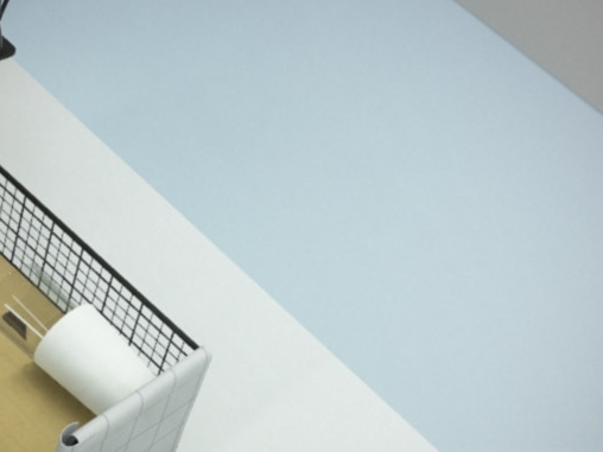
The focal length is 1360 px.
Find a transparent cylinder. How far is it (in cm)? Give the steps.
Pixel: (30, 298)
Opposite edges: (4, 334), (52, 281)
Size in pixels = √((52 - 4)² + (334 - 281)²) = 72 px
Real size ≈ 6.3 cm
Depth = focal length × real size / size in pixels = 1360 × 6.3 / 72 = 119.0 cm
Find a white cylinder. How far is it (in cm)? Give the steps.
Pixel: (63, 352)
Opposite edges: (64, 386), (120, 337)
Size in pixels = √((120 - 64)² + (386 - 337)²) = 74 px
Real size ≈ 6.5 cm
Depth = focal length × real size / size in pixels = 1360 × 6.5 / 74 = 119.5 cm
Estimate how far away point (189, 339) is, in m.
1.190
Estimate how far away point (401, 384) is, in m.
2.577
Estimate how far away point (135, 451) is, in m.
1.200
